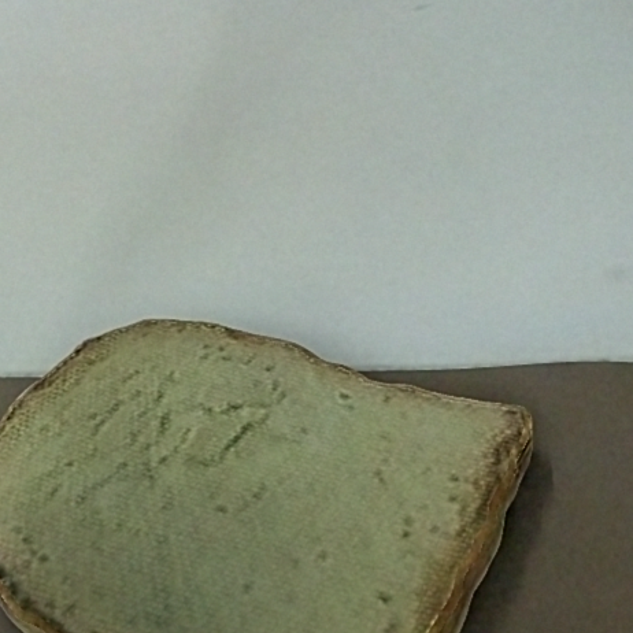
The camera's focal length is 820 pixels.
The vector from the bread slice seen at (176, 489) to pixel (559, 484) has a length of eleven centimetres.
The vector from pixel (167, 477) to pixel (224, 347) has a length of five centimetres.
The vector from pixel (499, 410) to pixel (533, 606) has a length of five centimetres.
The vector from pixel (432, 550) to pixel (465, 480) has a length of two centimetres.
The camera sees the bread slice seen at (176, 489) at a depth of twenty-two centimetres.
